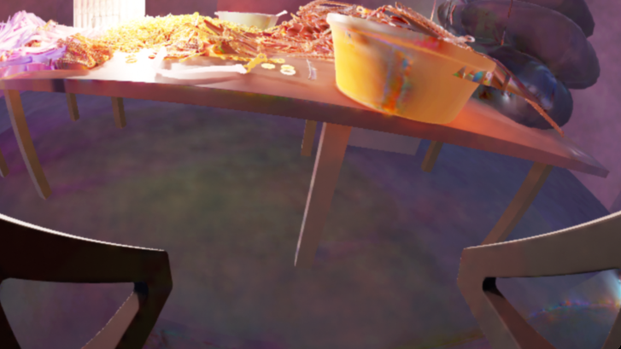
in gripper-cam coordinates, is pixel <337, 42> an up move or a down move? Answer in JSON. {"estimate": "up"}
Do we move right or left to line up with pixel <337, 42>? Answer in JSON. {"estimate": "right"}
Tell me the end-effector-frame translation to pixel <431, 104>. (Unit: cm) Answer in JSON. Positive means right and up and forward. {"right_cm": 17.3, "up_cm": 11.2, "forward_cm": 25.6}
Compute the left/right, up/down and forward/back components of the move to pixel <357, 94>, in the hand frame. (Unit: cm) Answer in JSON. Use signs: + is right and up and forward. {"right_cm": 7.2, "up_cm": 13.4, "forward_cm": 30.3}
How far forward of the tool tip is pixel <337, 42>, along the tool axis, in cm? Answer in JSON. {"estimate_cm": 29.6}
